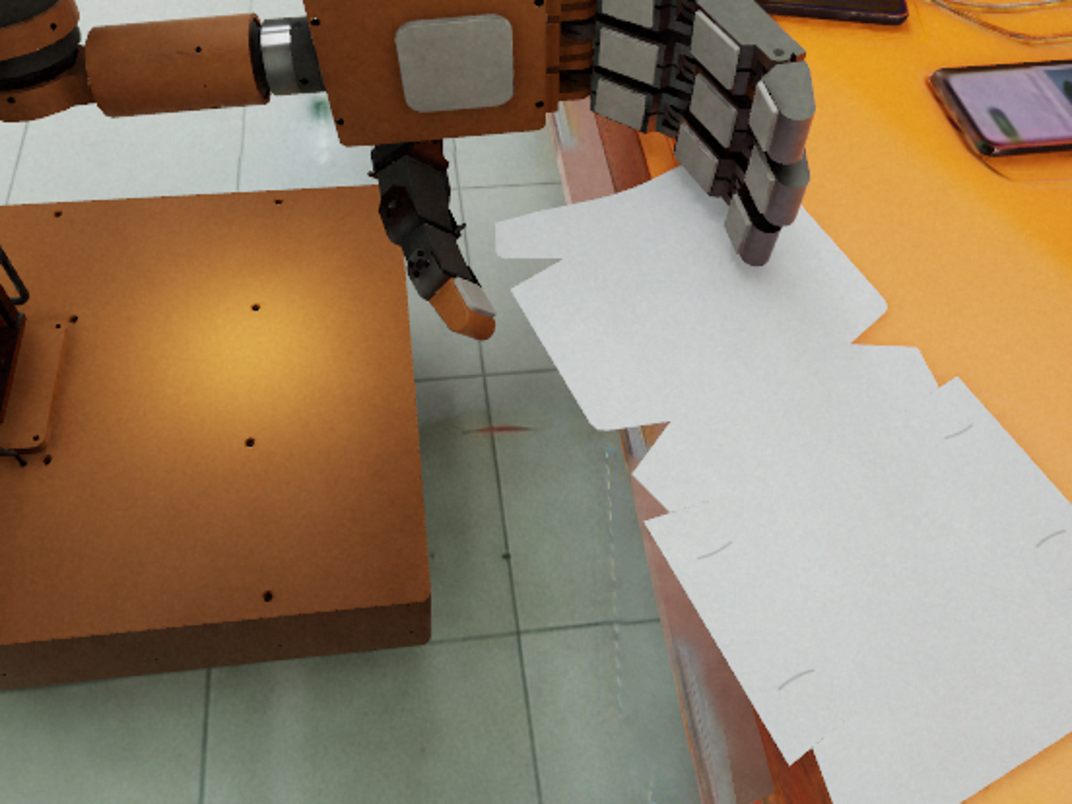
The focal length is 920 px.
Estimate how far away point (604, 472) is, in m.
1.36
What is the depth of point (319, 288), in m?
1.16
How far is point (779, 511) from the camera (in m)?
0.41
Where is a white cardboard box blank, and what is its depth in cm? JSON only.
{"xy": [791, 535], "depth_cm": 40.8}
